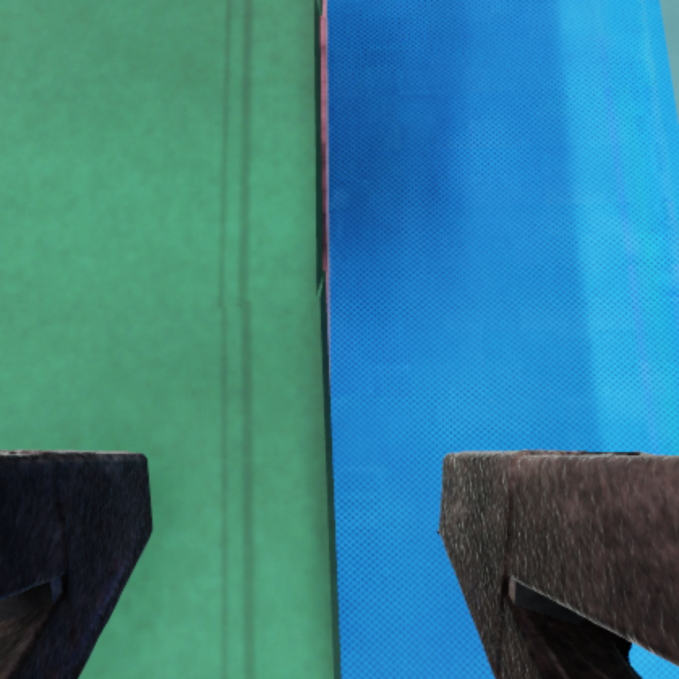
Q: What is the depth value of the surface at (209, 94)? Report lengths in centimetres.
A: 13.5 cm
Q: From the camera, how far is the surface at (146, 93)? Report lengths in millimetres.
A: 135 mm
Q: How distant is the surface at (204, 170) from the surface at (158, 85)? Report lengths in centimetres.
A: 2.2 cm
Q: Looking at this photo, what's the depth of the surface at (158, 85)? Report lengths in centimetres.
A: 13.5 cm
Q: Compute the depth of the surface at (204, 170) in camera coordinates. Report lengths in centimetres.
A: 13.0 cm
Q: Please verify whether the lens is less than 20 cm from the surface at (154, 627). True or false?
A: True
